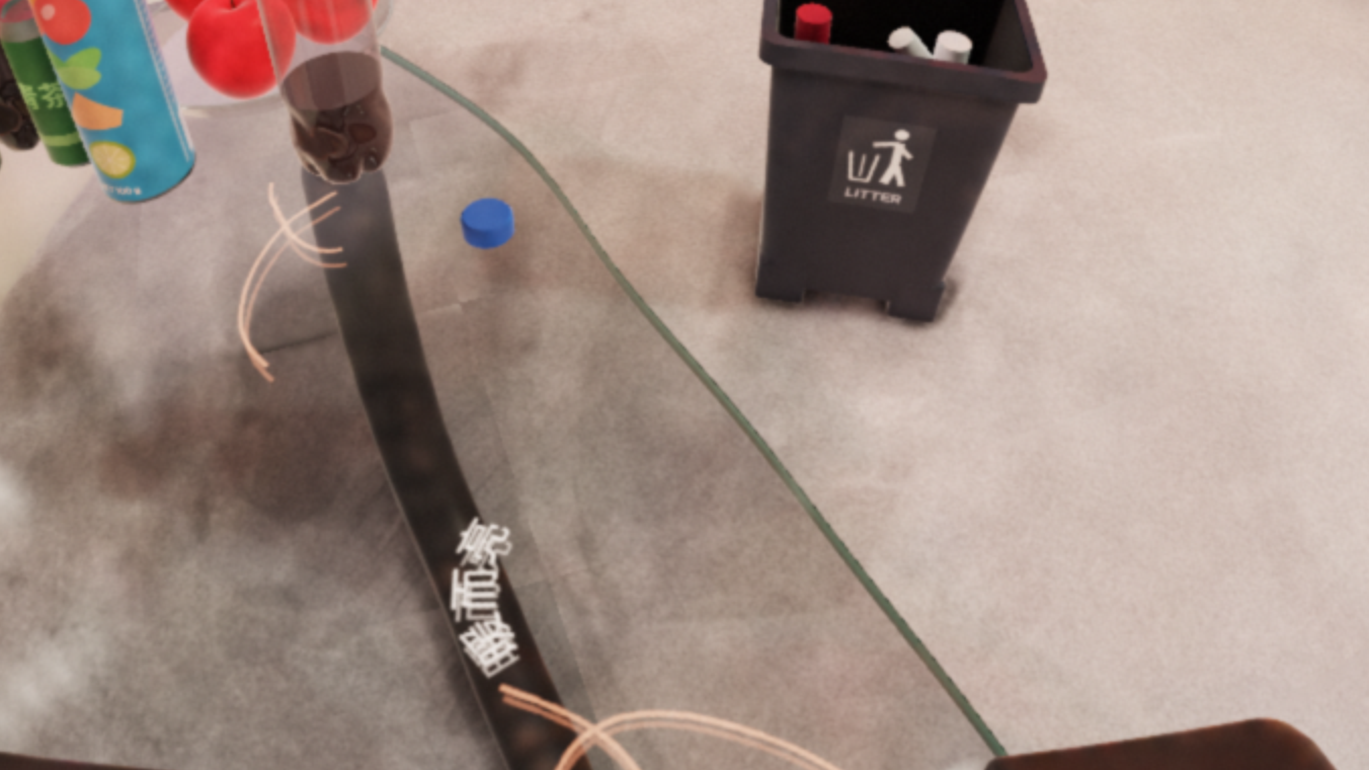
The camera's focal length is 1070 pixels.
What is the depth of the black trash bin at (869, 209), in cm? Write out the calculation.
Actual span ≈ 20.8 cm
Edge pixels: (769, 110), (1004, 140)
Span in the image = √((1004 - 769)² + (140 - 110)²) = 237 px
Depth = focal length × actual span / span in the image = 1070 × 20.8 / 237 = 93.9 cm
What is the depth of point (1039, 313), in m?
1.09
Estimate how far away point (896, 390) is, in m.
1.02
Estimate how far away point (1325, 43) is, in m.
1.52
